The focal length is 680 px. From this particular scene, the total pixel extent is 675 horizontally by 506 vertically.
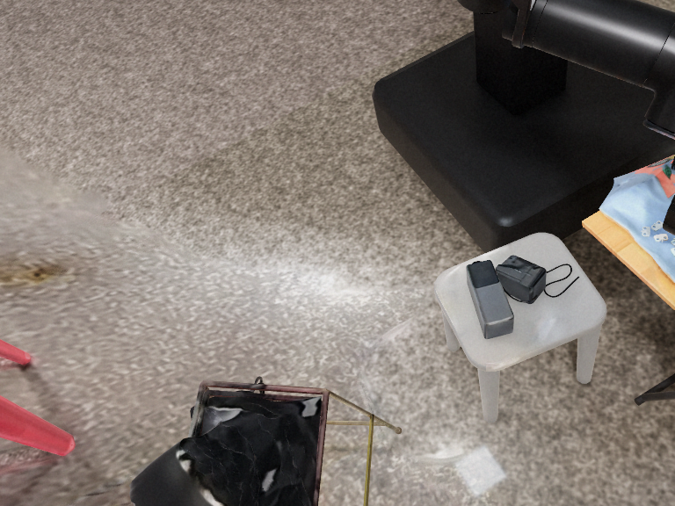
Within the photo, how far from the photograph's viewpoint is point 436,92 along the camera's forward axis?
5.471ft

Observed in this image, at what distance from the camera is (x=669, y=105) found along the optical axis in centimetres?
65.9

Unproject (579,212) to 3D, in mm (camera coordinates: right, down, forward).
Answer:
(524, -89, 1477)

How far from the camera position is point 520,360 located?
1.22 meters

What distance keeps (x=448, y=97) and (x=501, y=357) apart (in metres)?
0.71

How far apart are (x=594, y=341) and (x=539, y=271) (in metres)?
0.19

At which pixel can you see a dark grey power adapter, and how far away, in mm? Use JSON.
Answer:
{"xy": [485, 275], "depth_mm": 1238}

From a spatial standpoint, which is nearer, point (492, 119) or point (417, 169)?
point (492, 119)

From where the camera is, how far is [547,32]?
2.252 ft

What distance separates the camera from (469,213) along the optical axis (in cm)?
150.7

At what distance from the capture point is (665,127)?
66.2 centimetres

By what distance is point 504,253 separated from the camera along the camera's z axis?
133.6cm

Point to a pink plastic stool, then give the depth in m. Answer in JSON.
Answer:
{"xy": [24, 421], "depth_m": 1.458}

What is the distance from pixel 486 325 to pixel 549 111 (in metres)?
0.62

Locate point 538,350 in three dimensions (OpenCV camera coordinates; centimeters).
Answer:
(35.7, 17.3, 121.3)

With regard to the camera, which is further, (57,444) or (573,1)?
(57,444)

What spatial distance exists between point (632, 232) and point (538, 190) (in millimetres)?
444

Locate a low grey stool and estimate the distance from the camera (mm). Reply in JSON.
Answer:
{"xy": [556, 320], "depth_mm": 1232}

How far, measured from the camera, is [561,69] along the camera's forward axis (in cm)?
152.6

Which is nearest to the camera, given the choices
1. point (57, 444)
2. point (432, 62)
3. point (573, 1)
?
point (573, 1)

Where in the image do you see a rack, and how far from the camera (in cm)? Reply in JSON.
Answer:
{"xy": [207, 394], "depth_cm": 121.7}
